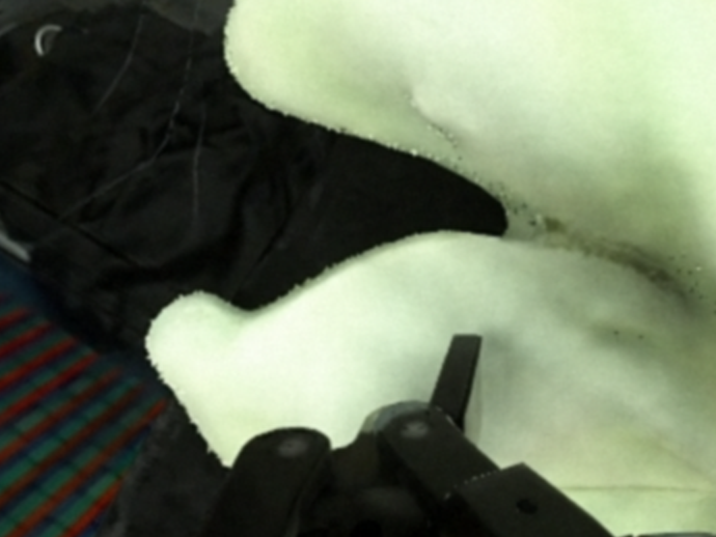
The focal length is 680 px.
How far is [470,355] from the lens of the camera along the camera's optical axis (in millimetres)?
145

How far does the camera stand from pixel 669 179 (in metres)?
0.126

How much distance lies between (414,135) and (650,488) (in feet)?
0.386

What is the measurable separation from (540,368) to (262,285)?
9.0 cm

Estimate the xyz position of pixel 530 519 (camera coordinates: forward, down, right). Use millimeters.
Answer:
(83, 29, 21)

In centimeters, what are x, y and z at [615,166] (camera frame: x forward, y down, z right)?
(13.3, -2.1, 5.4)

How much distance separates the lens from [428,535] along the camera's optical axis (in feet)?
0.390

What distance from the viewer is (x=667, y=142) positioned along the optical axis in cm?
12.2

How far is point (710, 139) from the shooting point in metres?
0.120

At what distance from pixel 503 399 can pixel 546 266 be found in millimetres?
37

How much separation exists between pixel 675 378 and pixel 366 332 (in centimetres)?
7.7

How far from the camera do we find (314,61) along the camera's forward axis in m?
0.161

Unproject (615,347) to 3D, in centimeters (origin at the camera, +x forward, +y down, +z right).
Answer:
(16.4, 2.0, 6.5)

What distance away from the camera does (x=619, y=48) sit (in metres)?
0.129

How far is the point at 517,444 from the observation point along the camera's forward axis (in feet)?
0.577

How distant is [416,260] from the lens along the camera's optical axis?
17.0cm
